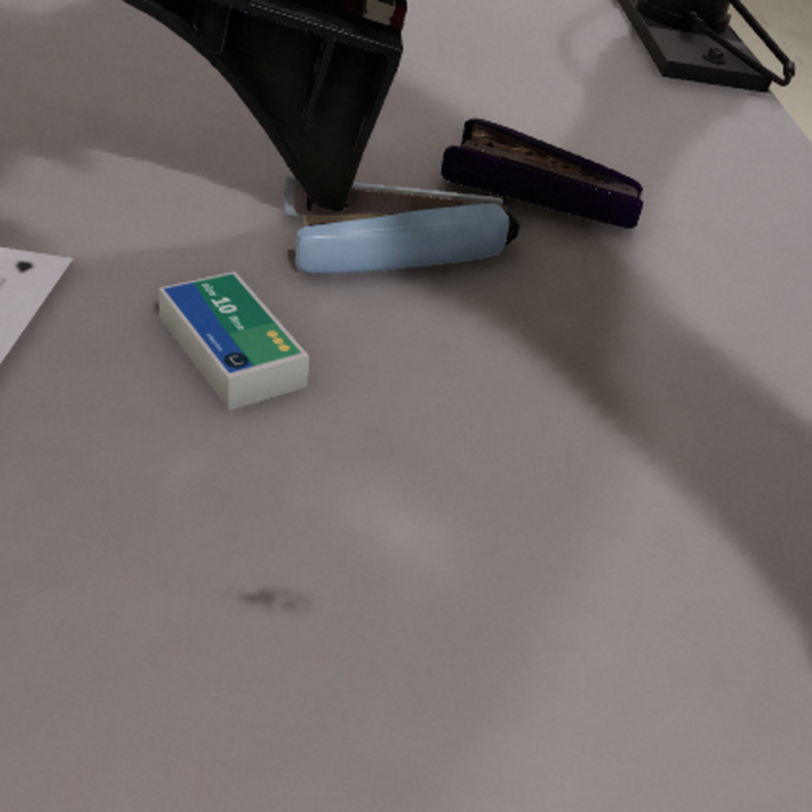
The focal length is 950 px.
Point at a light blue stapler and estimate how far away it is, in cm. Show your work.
Location: (404, 219)
Edge pixels: (303, 224), (504, 245)
Apparent size = sqrt((504 - 303)^2 + (245 - 224)^2) = 202 px
Real size ≈ 8.3 cm
Distance = focal length * real size / apparent size = 950 * 8.3 / 202 = 39.0 cm
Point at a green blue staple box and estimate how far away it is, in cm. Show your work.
Location: (238, 359)
Edge pixels: (196, 365), (268, 311)
Apparent size = sqrt((268 - 196)^2 + (365 - 311)^2) = 90 px
Real size ≈ 3.0 cm
Distance = focal length * real size / apparent size = 950 * 3.0 / 90 = 31.7 cm
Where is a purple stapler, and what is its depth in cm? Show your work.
Location: (544, 181)
Edge pixels: (448, 145), (641, 197)
Apparent size = sqrt((641 - 448)^2 + (197 - 145)^2) = 200 px
Real size ≈ 9.1 cm
Distance = focal length * real size / apparent size = 950 * 9.1 / 200 = 43.2 cm
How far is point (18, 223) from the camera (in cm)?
35.2
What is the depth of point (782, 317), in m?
0.406
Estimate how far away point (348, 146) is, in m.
0.361
